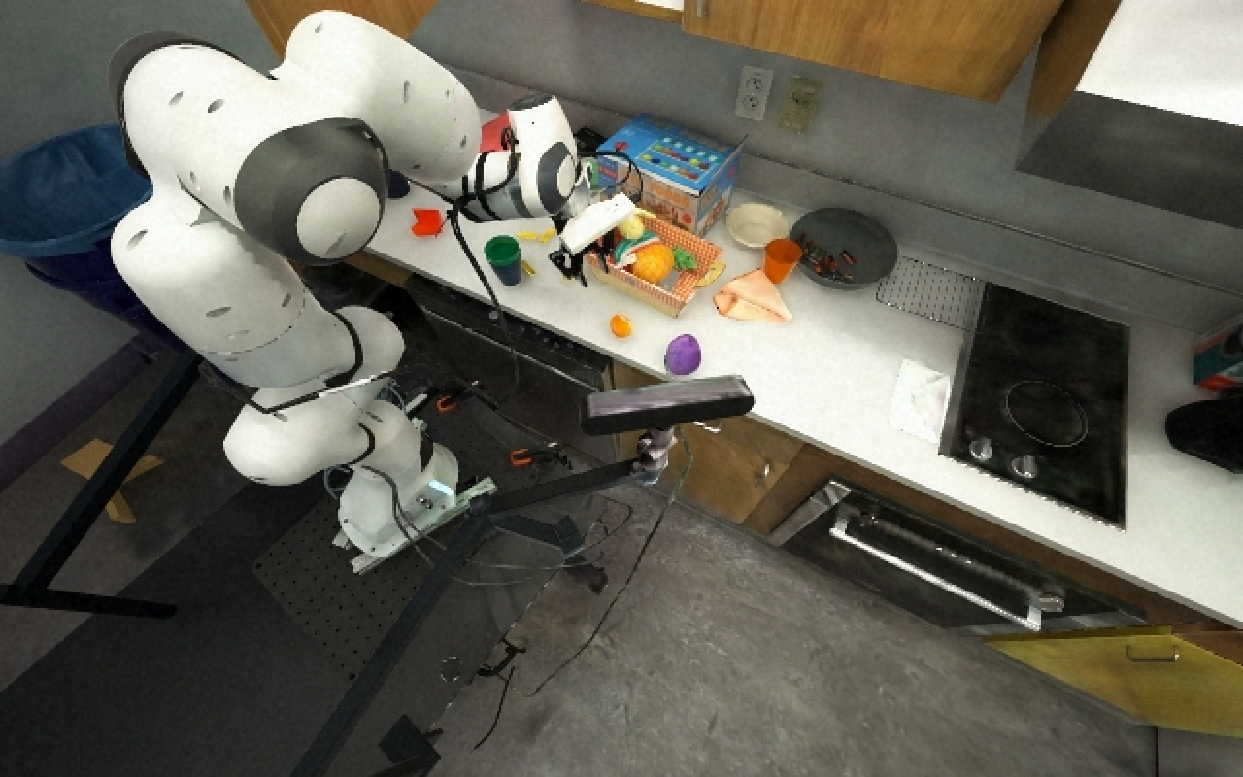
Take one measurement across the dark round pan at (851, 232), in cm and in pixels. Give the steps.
Real size ≈ 25.5 cm
Edges: (790, 232), (895, 267)
Size in pixels = √((895 − 790)² + (267 − 232)²) = 111 px
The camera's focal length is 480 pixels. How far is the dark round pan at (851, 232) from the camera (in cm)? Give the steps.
Distance from the camera = focal length × real size / size in pixels = 480 × 25.5 / 111 = 110.3 cm
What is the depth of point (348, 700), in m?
0.463
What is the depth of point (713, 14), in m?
0.702
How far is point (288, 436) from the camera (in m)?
0.552
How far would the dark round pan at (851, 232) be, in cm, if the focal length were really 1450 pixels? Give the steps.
Distance from the camera = focal length × real size / size in pixels = 1450 × 25.5 / 111 = 333.1 cm
